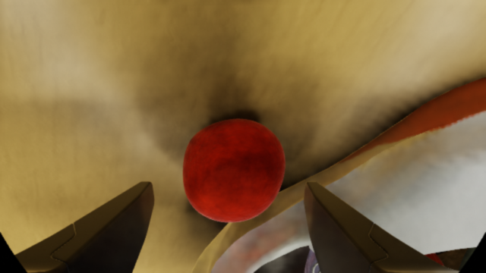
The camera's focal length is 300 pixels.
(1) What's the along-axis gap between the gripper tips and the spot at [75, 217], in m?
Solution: 0.056 m
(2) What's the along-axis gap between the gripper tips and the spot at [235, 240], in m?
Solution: 0.020 m
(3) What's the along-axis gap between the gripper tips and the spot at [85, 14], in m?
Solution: 0.014 m
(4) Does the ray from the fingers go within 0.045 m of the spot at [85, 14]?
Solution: no
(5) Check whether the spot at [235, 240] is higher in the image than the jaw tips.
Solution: no
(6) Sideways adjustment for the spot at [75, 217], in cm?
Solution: left: 10.3 cm
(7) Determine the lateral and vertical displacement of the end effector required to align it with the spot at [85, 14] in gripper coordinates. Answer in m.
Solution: left: 0.051 m, up: 0.066 m
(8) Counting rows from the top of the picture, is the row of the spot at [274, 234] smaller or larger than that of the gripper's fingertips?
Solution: larger
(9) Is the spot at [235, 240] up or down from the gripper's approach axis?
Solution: down
